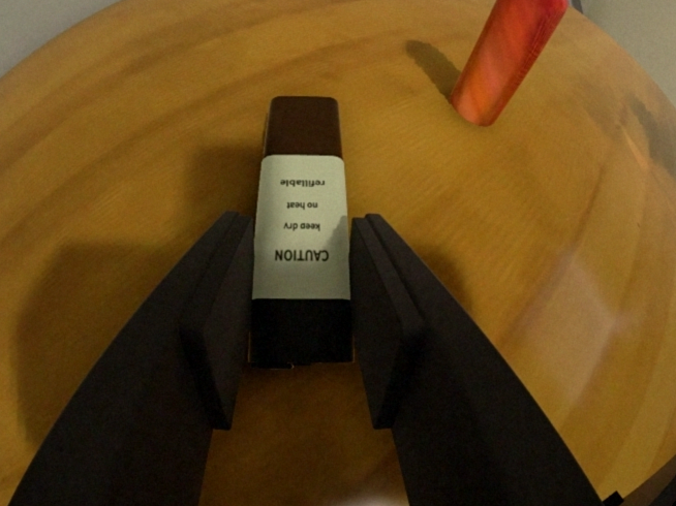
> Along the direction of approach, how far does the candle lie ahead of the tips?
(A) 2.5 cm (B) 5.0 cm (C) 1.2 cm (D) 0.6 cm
A
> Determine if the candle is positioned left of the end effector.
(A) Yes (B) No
B
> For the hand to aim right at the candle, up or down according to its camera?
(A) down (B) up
B
